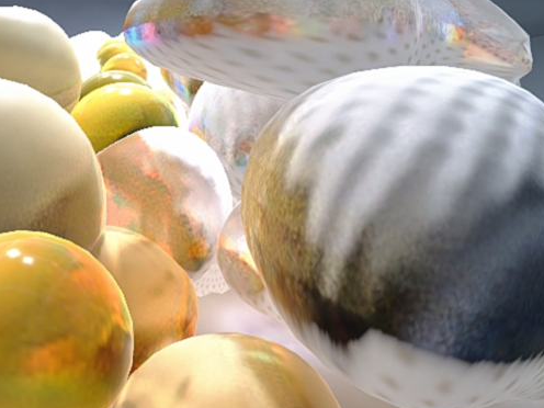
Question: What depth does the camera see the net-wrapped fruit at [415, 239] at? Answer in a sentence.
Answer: The camera sees the net-wrapped fruit at [415, 239] at a depth of 52 mm.

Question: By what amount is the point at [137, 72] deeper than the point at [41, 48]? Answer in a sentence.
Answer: The difference in camera distance, the point at [137, 72] minus the point at [41, 48], is 209 mm.

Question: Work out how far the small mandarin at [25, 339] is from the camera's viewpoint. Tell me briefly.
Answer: The small mandarin at [25, 339] sits 50 mm from the camera.

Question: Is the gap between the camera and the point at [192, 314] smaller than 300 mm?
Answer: yes

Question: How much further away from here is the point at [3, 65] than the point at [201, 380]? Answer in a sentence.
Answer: The camera's distance to the point at [3, 65] is greater than its distance to the point at [201, 380] by 46 mm.

